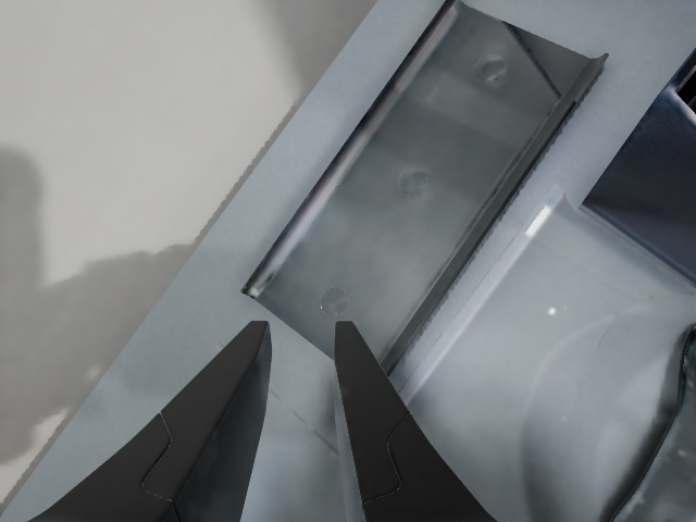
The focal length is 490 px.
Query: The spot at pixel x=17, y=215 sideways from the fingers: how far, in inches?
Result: 3.4 inches left
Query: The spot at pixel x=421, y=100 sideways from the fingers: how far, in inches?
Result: 1.6 inches right
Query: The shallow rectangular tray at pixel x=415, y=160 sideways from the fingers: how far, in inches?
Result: 1.5 inches right
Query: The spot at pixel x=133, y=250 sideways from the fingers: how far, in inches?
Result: 2.9 inches left
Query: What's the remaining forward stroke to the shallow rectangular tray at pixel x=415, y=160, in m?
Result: approx. 0.101 meters
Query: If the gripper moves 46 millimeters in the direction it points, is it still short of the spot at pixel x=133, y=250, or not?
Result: yes
